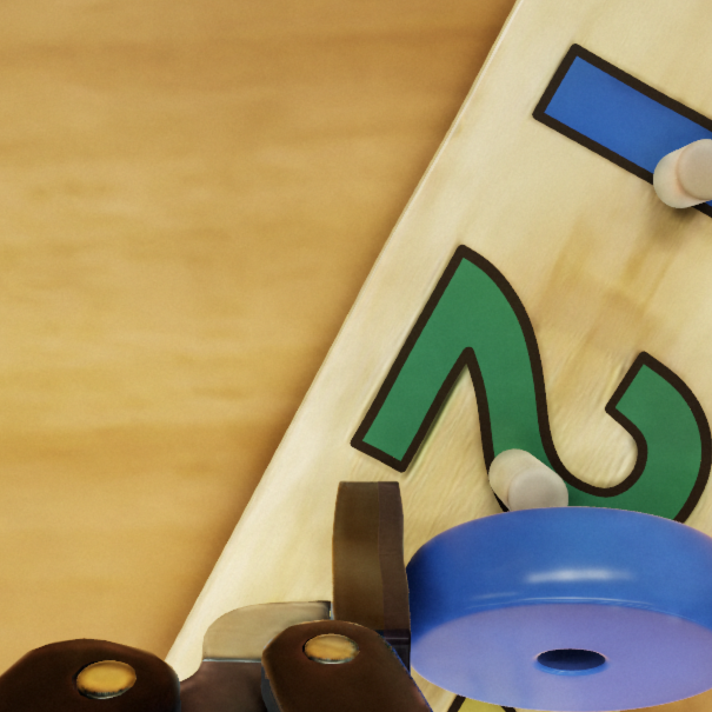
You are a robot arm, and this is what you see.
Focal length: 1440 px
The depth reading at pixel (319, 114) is 189mm.
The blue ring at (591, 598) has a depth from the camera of 141mm.
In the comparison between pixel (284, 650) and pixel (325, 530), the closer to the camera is pixel (284, 650).
